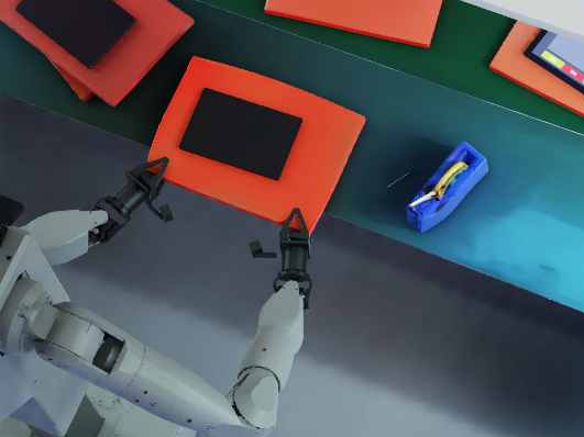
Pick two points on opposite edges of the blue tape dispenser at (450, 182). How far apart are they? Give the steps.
Actual size ≈ 22.4 cm
Endpoints: (412, 226), (478, 152)
Apparent size = √((478 − 412)² + (226 − 152)²) = 99 px
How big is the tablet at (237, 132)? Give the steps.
Actual size ≈ 24.8 cm
Endpoints: (191, 117), (291, 150)
Apparent size = √((291 − 191)² + (150 − 117)²) = 105 px
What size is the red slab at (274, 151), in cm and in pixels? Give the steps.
Actual size ≈ 43.7 cm
Endpoints: (167, 109), (338, 177)
Apparent size = √((338 − 167)² + (177 − 109)²) = 184 px
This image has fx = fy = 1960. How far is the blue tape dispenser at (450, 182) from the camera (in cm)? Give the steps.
Depth = focal length × actual size ÷ apparent size = 1960 × 22.4 ÷ 99 = 443.5 cm
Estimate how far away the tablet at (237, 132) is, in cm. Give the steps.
Depth = focal length × actual size ÷ apparent size = 1960 × 24.8 ÷ 105 = 462.9 cm
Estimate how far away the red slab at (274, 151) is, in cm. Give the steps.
Depth = focal length × actual size ÷ apparent size = 1960 × 43.7 ÷ 184 = 465.5 cm
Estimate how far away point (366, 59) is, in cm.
460.8
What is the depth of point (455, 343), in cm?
520.7
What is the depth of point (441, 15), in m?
4.636
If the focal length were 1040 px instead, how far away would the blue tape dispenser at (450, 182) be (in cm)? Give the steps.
Depth = focal length × actual size ÷ apparent size = 1040 × 22.4 ÷ 99 = 235.3 cm
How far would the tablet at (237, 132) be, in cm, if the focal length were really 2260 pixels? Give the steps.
Depth = focal length × actual size ÷ apparent size = 2260 × 24.8 ÷ 105 = 533.8 cm
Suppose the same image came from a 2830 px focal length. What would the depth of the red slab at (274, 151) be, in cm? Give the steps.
Depth = focal length × actual size ÷ apparent size = 2830 × 43.7 ÷ 184 = 672.1 cm
